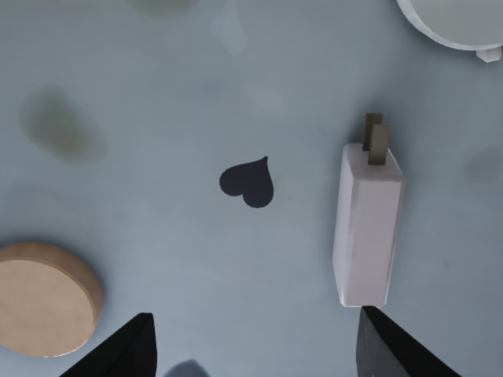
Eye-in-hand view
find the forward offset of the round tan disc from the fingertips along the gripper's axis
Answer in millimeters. 92
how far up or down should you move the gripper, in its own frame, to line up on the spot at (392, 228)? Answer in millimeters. 16 down
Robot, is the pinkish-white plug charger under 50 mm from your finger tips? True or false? false
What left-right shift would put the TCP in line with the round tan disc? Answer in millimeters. 94 left
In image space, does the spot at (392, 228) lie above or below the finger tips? above
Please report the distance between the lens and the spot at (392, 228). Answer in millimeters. 184
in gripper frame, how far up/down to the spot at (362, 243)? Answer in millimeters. 23 down
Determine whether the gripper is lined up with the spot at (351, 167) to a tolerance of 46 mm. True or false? true
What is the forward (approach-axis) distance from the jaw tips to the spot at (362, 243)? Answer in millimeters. 73
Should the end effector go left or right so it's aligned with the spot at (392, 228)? right
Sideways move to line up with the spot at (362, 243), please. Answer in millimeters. 38 right
